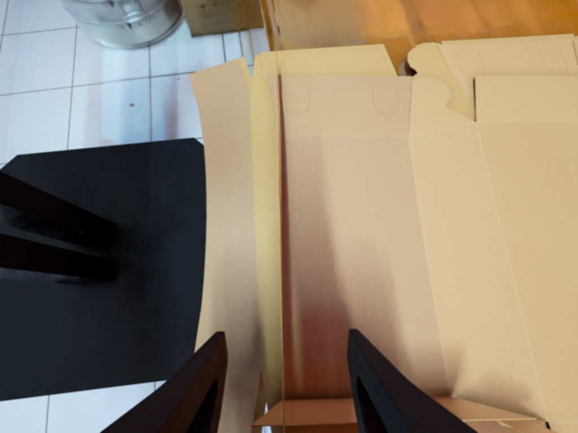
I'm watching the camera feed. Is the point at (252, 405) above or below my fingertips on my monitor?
Below

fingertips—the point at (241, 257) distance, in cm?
8.3 cm

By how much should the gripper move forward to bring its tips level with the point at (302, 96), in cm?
15.1 cm

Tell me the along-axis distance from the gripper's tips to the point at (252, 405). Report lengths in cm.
2.8 cm

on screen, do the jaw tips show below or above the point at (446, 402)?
Above

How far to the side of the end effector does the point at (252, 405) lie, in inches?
Left: 0.8 in

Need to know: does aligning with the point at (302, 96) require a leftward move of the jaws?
No

